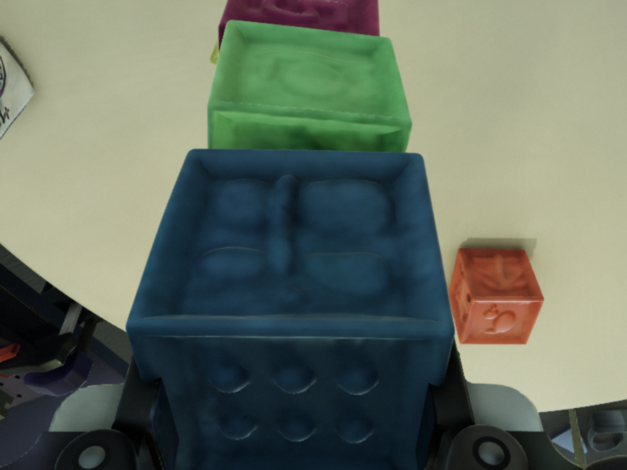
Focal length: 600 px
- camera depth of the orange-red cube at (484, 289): 17.9in
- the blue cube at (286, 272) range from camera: 4.4in
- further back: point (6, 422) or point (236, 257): Point (6, 422)
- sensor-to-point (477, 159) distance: 16.7in
